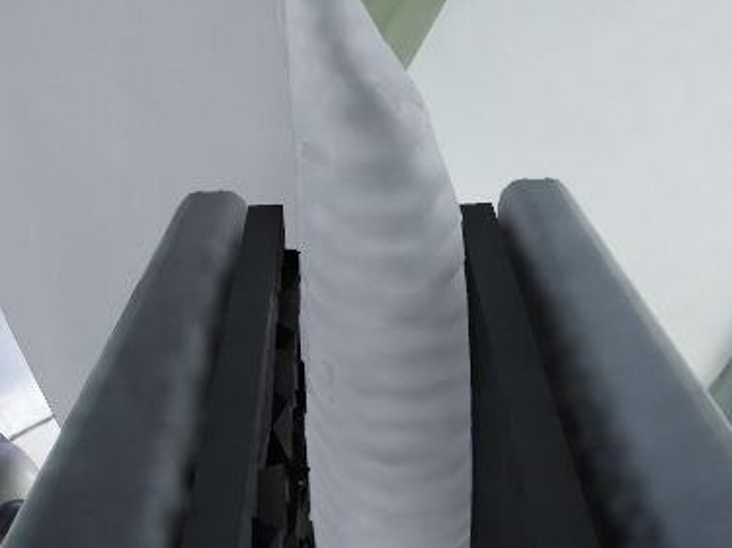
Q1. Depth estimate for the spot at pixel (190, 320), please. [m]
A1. 0.068 m.

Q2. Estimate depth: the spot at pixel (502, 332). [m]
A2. 0.068 m.

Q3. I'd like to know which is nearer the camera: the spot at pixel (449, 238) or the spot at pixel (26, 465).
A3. The spot at pixel (449, 238).

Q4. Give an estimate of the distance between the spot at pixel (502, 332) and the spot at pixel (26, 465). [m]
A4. 0.268 m.

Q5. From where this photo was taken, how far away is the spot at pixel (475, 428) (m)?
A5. 0.078 m.

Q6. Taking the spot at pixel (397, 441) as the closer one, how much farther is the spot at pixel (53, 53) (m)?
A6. 0.100 m.

